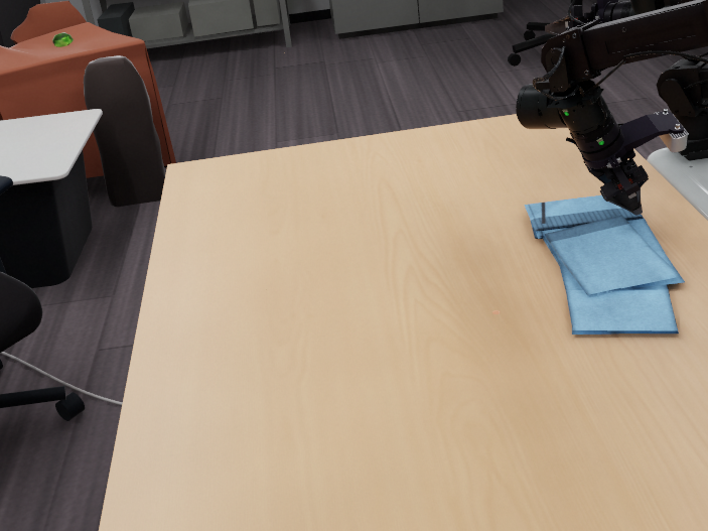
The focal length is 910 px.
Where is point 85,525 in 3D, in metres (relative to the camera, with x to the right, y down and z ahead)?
(-0.558, 0.539, 1.910)

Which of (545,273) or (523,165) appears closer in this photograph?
(545,273)

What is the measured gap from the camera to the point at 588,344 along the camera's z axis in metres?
1.066

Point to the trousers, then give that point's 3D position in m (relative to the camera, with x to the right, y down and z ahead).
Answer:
(615, 245), at (0.351, -0.027, 1.225)

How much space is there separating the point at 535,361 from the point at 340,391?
0.225 meters

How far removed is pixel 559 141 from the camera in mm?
1582

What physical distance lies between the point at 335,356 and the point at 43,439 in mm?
1321

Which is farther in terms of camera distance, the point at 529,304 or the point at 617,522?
the point at 529,304

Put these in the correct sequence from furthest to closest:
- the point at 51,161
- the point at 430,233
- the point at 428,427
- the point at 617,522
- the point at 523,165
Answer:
the point at 51,161 → the point at 523,165 → the point at 430,233 → the point at 428,427 → the point at 617,522

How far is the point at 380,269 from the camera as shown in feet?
4.161

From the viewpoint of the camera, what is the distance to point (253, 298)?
123.8 cm

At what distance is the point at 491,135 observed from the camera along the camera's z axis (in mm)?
1639

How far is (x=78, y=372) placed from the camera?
2.400 meters

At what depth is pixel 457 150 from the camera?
1597mm

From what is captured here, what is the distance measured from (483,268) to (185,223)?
1.658 feet

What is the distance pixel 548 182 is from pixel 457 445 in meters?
0.629

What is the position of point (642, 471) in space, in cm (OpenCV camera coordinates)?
(27.6, 19.6, 88.1)

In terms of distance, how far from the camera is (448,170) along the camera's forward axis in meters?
1.528
